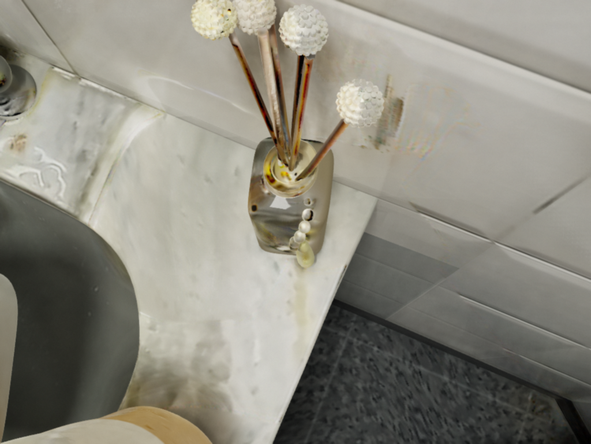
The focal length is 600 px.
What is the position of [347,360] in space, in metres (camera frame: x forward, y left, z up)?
(1.306, -0.112, -0.301)

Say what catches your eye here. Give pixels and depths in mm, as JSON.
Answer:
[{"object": "scented reed", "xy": [360, 102], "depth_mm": 263}]

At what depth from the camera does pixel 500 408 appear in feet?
4.192

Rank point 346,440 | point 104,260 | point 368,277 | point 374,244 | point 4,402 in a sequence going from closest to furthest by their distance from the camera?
point 4,402 < point 104,260 < point 374,244 < point 368,277 < point 346,440

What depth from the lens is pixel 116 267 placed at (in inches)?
24.65

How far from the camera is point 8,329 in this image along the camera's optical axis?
0.456m

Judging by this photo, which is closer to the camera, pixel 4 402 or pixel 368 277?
pixel 4 402

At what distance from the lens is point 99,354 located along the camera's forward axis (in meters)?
0.640

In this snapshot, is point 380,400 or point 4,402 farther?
point 380,400

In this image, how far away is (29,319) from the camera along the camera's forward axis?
66.5cm

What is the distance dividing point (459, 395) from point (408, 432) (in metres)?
0.134

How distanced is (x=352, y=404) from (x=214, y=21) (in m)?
1.121

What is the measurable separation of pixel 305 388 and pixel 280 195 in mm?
961

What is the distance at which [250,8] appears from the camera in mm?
293

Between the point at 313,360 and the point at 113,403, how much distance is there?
29.32 inches

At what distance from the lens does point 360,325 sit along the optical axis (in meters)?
1.323

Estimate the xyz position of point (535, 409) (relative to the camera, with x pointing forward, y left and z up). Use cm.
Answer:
(127.6, -51.1, -39.8)

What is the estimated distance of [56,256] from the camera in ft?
2.165
